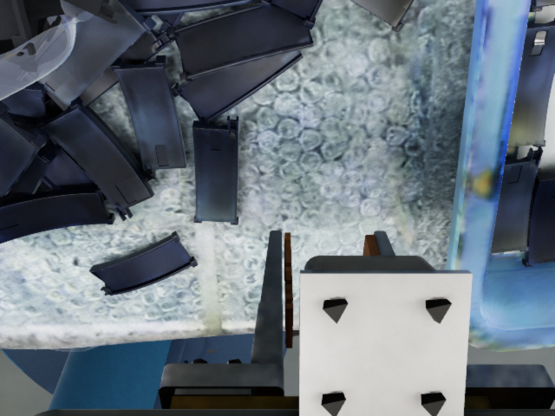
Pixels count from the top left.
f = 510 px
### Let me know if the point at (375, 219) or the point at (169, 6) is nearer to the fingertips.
point at (375, 219)

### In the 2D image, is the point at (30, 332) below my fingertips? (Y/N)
Y

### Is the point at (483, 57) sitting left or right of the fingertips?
right

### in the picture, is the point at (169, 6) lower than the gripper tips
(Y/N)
N

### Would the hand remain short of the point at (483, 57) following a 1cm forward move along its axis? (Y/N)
Y

